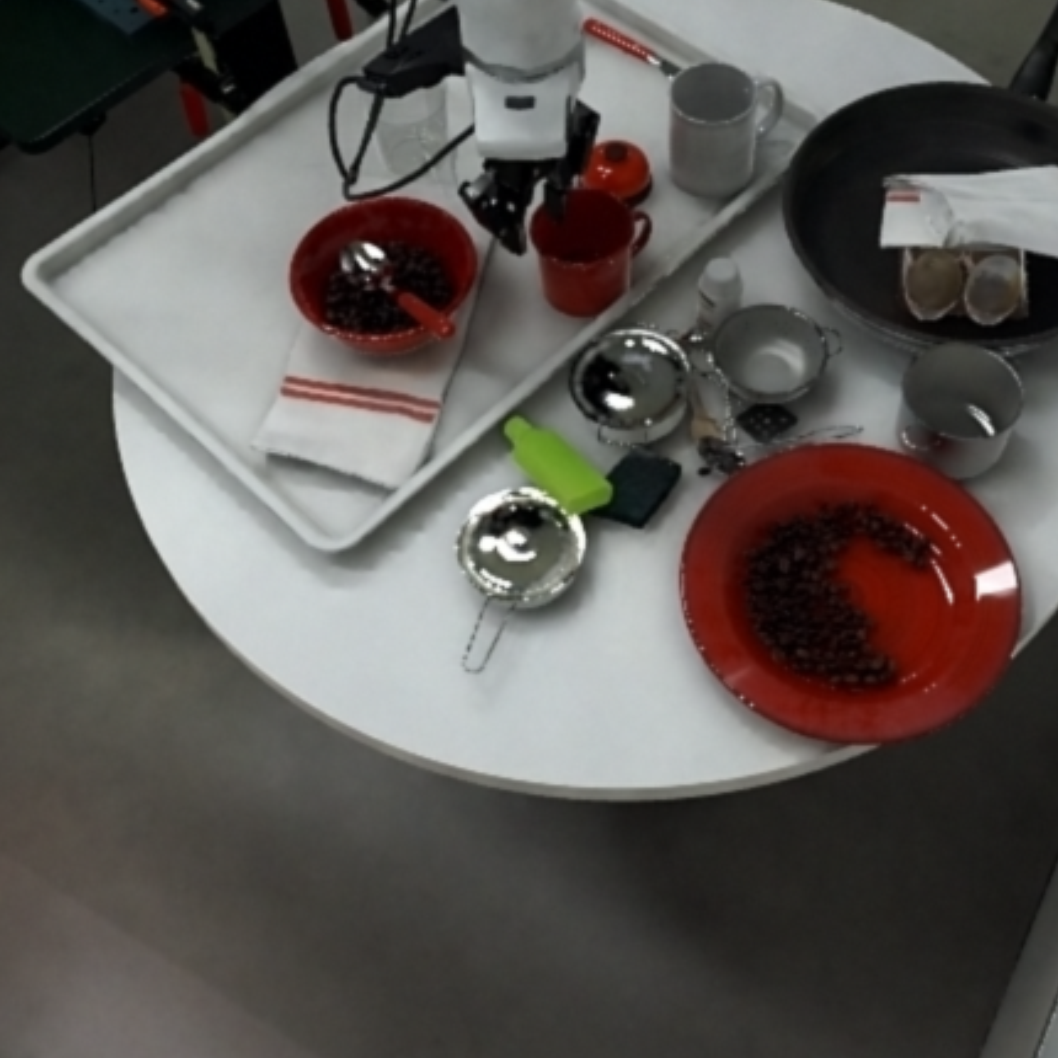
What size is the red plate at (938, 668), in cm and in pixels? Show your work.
True size ≈ 25.8 cm
Edge pixels: (679, 594), (1021, 594)
Apparent size = 1021 − 679 = 342 px
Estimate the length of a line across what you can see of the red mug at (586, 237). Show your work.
True size ≈ 11.0 cm
Edge pixels: (557, 309), (605, 192)
Apparent size = √((605 − 557)² + (309 − 192)²) = 126 px
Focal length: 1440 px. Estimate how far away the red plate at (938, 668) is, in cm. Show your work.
Distance from the camera = focal length × true size / apparent size = 1440 × 25.8 / 342 = 108.6 cm
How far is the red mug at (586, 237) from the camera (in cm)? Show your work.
Distance from the camera = focal length × true size / apparent size = 1440 × 11.0 / 126 = 125.7 cm
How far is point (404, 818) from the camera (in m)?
1.79
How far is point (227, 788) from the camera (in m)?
1.82
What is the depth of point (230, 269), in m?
1.33
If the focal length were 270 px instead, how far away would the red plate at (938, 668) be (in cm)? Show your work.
Distance from the camera = focal length × true size / apparent size = 270 × 25.8 / 342 = 20.4 cm
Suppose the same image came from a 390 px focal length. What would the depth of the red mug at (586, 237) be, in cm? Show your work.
Distance from the camera = focal length × true size / apparent size = 390 × 11.0 / 126 = 34.0 cm
